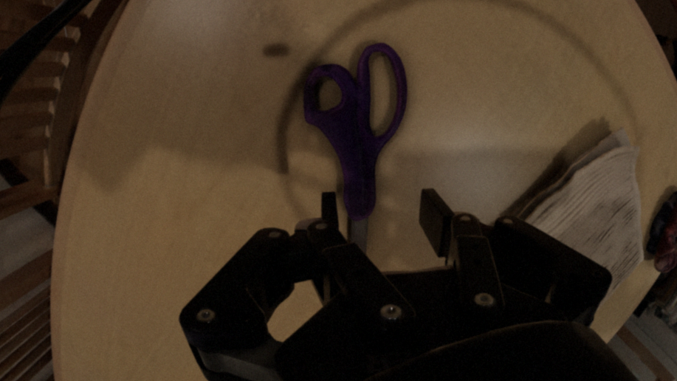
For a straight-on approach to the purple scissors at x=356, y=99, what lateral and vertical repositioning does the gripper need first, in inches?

Correction is 0.4 inches left and 2.2 inches up.

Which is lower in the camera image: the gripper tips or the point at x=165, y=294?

In the camera image, the point at x=165, y=294 appears lower than the gripper tips.

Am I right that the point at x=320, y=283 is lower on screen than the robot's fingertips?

Yes.

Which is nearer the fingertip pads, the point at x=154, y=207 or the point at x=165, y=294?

The point at x=154, y=207 is the nearer one.

